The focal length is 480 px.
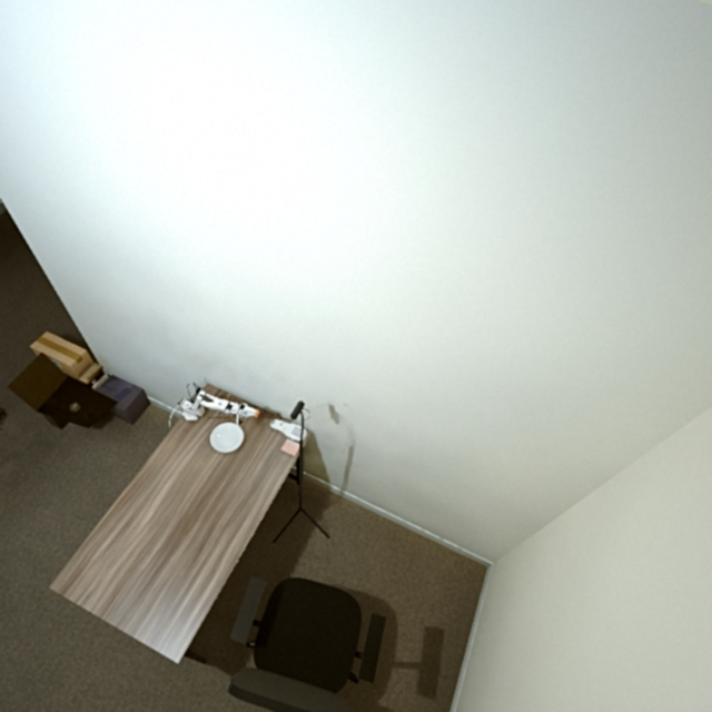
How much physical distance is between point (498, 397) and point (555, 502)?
0.719 metres

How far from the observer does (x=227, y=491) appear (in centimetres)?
240.6

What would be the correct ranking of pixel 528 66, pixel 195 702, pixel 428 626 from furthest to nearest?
pixel 428 626 > pixel 195 702 > pixel 528 66

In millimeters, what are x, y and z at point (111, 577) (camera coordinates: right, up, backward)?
(-1094, -994, -2128)

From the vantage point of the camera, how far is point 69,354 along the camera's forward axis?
3176mm

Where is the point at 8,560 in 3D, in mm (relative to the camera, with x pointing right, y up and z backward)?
(-2041, -1199, -2789)

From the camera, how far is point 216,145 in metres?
1.461

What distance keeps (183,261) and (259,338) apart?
1.525 feet

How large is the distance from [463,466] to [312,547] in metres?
1.276

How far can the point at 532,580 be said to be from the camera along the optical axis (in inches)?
86.91

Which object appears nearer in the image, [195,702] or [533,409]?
[533,409]

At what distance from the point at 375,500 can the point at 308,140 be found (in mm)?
2297

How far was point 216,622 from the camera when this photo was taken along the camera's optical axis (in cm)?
270.3

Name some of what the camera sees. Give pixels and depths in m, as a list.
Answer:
- white plate [228,436]: 2.574 m

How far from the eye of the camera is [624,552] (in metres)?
1.525

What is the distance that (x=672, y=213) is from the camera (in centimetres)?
105.3

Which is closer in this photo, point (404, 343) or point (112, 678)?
point (404, 343)

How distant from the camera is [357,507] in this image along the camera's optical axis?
3.164m
